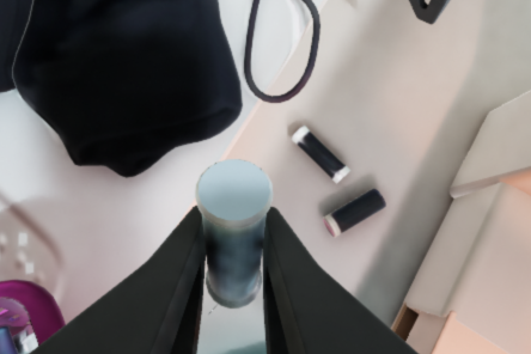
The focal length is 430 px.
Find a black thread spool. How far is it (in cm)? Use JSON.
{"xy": [301, 139], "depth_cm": 39.2}
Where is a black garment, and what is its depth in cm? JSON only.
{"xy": [104, 24], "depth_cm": 30.8}
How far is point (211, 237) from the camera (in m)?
0.097
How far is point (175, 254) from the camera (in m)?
0.083
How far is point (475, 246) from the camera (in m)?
0.297
